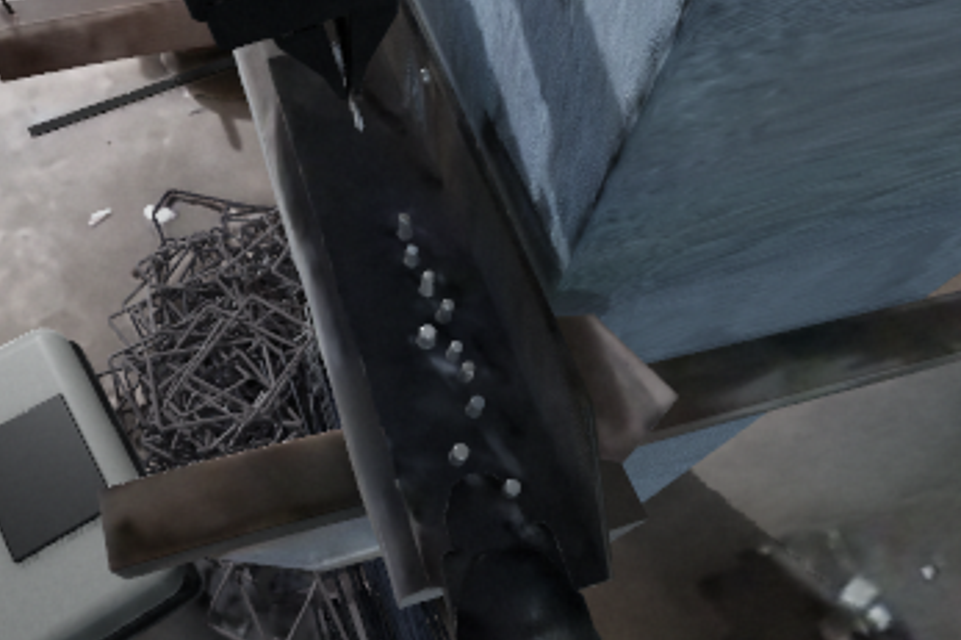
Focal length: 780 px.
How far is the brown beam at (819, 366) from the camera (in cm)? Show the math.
Actual size: about 4.8 cm
Edges: (809, 324), (827, 395)
Size in the image = sqrt((827 - 809)^2 + (395 - 324)^2) = 73 px
Distance from the camera = focal length * actual size / size in the image = 780 * 4.8 / 73 = 51.3 cm
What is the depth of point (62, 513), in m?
1.08
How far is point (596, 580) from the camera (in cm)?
29.1
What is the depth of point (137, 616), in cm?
107.0
